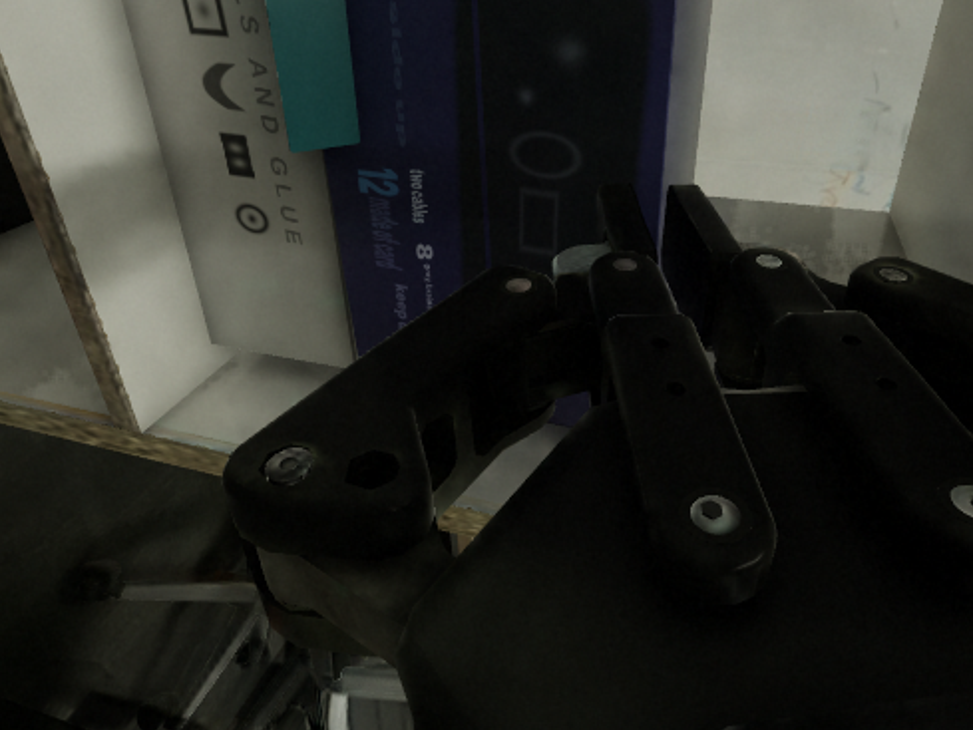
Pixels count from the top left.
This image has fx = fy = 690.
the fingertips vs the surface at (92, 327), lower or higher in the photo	Higher.
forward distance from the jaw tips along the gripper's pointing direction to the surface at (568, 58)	0.039 m.
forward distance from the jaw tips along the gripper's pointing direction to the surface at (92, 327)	0.049 m.
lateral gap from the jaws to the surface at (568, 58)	Left: 0.016 m.
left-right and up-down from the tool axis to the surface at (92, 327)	Left: 0.172 m and down: 0.060 m.
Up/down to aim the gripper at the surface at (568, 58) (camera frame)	Up.
